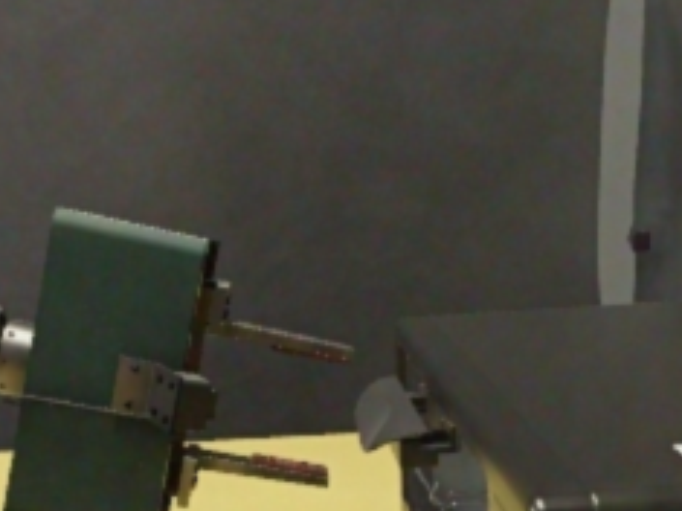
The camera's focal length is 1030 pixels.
What's the straight distance from pixel column 18, row 59 over to pixel column 114, row 329? Report lengths in m.
The actual distance between pixel column 18, row 59 and pixel column 114, row 329 is close to 0.9 m.

how far away is pixel column 323, row 82 from the camera in this shot
Report lengths in m.
The camera sees pixel column 323, row 82 at a depth of 1.3 m.

Is pixel column 18, row 59 less than 3 m out from the lens? (Y/N)
Y

Please report the distance between the lens and pixel column 459, row 91. Report lengths in m.
The distance from the camera to pixel column 459, row 91 is 1.3 m.

please estimate depth for pixel column 544, row 62
Report lengths in m.
Pixel column 544, row 62 appears at a camera distance of 1.3 m.

What's the depth of pixel column 117, row 161 in this frame? Report lengths in m.
Measured from the camera, pixel column 117, row 161 is 1.3 m away.

distance from camera to pixel column 143, row 323? Report lengths in m.
The distance between the lens and pixel column 143, row 323 is 0.5 m.

